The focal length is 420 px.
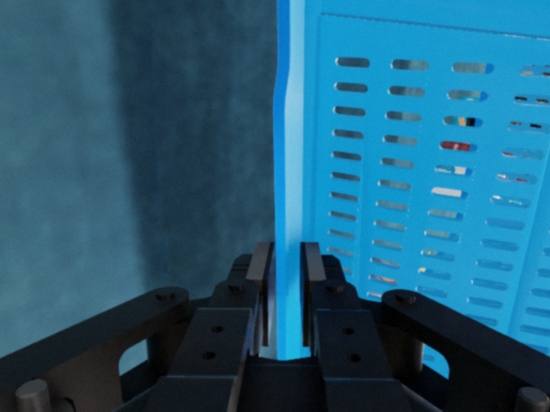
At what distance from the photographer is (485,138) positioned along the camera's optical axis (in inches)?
4.71

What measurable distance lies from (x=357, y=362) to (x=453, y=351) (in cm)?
2.9

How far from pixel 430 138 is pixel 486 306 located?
0.061 metres

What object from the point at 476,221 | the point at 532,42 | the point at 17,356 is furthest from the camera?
the point at 476,221

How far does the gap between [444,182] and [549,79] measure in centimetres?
3.8

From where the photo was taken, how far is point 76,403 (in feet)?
0.289

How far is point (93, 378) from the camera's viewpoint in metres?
0.091

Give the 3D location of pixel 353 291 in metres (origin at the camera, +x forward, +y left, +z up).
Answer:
(0.114, -0.021, -0.023)

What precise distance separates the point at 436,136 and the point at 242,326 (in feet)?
0.264

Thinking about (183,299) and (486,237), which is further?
(486,237)

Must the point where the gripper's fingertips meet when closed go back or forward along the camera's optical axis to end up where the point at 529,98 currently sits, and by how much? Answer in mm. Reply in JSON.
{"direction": "forward", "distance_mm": 212}

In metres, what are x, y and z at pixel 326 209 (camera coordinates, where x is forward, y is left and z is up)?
(0.152, -0.018, -0.001)

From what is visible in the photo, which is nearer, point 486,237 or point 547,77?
point 547,77

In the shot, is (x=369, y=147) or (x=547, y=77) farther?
(x=369, y=147)

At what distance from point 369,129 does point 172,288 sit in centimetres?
7.6

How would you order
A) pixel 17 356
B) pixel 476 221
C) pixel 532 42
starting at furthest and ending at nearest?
pixel 476 221 → pixel 532 42 → pixel 17 356

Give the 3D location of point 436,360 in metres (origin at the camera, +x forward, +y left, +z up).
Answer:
(0.157, -0.060, -0.058)

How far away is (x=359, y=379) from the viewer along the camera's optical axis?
0.067 meters

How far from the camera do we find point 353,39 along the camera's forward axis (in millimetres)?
125

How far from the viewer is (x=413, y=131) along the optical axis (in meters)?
0.127

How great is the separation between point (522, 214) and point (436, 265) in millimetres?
31

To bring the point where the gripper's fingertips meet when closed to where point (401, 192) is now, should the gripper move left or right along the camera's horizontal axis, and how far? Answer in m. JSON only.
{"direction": "right", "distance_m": 0.036}

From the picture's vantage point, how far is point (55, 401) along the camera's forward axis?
0.085 metres

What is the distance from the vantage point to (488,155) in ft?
0.397

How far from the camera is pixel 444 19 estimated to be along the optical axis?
0.374ft

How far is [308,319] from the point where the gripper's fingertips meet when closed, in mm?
33

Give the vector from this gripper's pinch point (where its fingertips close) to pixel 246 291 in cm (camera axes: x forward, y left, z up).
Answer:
(-4.1, 1.2, 0.2)
